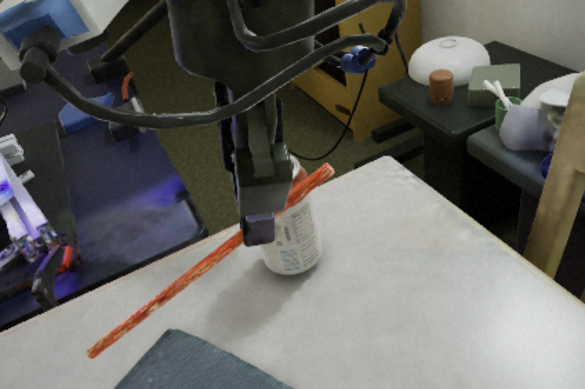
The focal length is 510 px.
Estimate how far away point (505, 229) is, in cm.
153.7
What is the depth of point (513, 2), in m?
1.49
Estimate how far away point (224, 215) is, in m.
1.84
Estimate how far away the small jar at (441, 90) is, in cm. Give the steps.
Real size: about 9.1 cm
Edges: (441, 68), (441, 104)
Size in pixels = 104 - 68 = 36 px
Distance = focal length * real size / size in pixels = 510 * 9.1 / 36 = 128.9 cm
